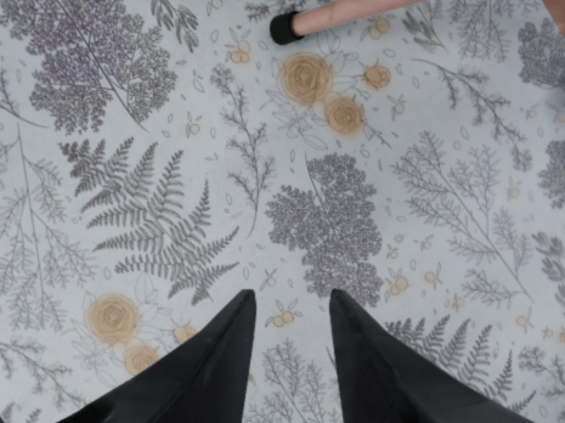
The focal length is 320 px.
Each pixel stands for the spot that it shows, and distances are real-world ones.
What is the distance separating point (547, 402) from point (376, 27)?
1.131 feet

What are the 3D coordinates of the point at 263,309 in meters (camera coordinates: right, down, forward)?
(-0.015, 0.078, 0.258)

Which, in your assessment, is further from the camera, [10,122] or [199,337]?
[10,122]

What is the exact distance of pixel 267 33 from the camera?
0.243 m

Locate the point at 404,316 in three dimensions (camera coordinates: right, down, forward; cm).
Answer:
(10.0, 8.6, 26.0)

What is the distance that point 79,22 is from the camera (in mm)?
241

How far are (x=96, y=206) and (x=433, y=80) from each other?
0.278 metres

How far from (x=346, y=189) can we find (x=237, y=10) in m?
0.158

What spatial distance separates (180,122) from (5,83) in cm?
12.8

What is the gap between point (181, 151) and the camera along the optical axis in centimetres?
24.8

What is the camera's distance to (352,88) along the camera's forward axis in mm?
246

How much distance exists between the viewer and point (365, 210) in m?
0.253

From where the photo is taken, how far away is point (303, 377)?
0.861 ft

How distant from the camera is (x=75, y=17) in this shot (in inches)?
9.50

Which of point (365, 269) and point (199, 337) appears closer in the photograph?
point (199, 337)

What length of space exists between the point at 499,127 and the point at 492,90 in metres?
0.029

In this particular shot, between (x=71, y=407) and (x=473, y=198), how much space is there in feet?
1.185

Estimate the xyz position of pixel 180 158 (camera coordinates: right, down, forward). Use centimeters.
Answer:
(-7.7, -4.0, 24.9)

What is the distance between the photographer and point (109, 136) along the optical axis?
0.247m

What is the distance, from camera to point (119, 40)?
243 millimetres

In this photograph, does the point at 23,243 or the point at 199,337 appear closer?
the point at 199,337
